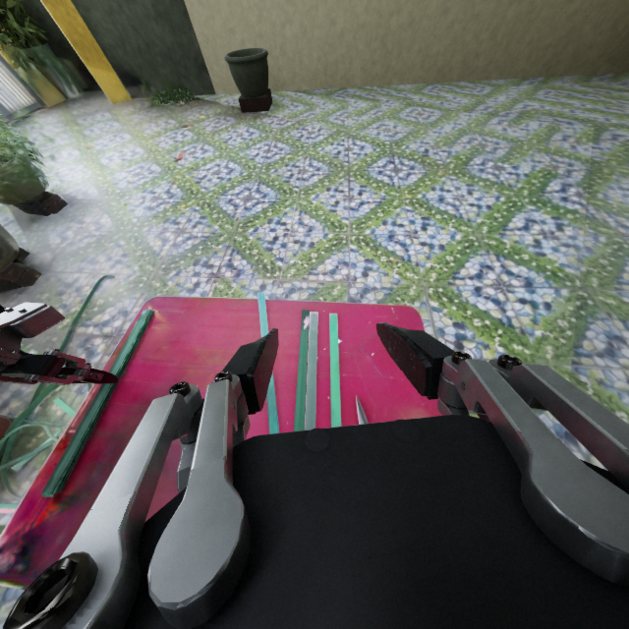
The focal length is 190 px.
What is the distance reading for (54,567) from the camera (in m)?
0.021

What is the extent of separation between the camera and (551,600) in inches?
0.83

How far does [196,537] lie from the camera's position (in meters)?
0.024

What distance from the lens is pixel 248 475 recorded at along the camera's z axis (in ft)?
0.121

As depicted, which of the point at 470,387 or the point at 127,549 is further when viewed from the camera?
the point at 470,387

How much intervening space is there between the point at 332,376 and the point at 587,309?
1.407 meters

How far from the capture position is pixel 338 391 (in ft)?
1.043

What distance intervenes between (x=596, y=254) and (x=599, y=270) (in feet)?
0.446

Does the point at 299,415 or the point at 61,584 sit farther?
the point at 299,415

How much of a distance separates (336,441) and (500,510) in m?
0.027

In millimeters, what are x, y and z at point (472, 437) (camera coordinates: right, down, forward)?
(33, 26, 39)

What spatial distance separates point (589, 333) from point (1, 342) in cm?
172.1

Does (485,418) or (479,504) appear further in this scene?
(485,418)

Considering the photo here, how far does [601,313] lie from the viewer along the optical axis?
2.887 ft

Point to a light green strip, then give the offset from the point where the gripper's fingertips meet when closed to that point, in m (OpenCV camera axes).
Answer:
[336, 396], offset (0.028, 0.129, 0.179)

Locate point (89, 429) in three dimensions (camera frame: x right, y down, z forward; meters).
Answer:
(-0.372, 0.191, 0.307)

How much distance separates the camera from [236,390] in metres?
0.065

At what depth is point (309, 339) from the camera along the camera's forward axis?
0.368 m
